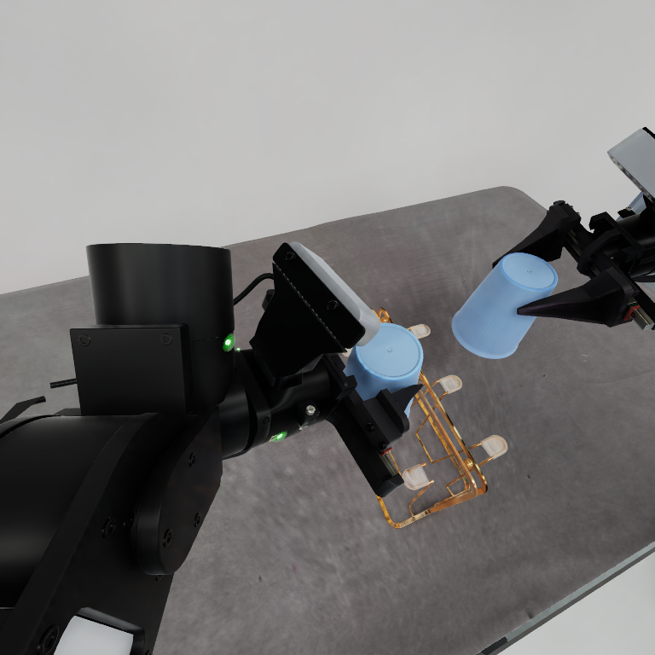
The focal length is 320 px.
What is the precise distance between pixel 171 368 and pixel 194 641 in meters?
0.406

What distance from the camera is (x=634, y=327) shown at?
62.3cm

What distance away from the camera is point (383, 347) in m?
0.261

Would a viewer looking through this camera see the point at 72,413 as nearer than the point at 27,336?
Yes

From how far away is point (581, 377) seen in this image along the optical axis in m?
0.554

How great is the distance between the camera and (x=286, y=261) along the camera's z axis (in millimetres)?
176

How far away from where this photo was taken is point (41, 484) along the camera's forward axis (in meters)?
0.079

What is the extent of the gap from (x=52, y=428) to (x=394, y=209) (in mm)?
857

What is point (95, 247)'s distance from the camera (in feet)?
0.416

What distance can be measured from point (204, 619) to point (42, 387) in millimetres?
431

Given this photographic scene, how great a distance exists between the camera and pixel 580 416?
0.511m

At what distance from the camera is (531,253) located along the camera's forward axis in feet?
1.148

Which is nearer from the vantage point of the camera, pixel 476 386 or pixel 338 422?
pixel 338 422

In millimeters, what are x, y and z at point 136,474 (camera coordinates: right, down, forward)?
(-54, 42, 89)

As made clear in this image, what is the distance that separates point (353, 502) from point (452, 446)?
19.4 centimetres

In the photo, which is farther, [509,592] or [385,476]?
[509,592]

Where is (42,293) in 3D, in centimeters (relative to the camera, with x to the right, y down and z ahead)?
(-57.1, -6.7, 63.4)
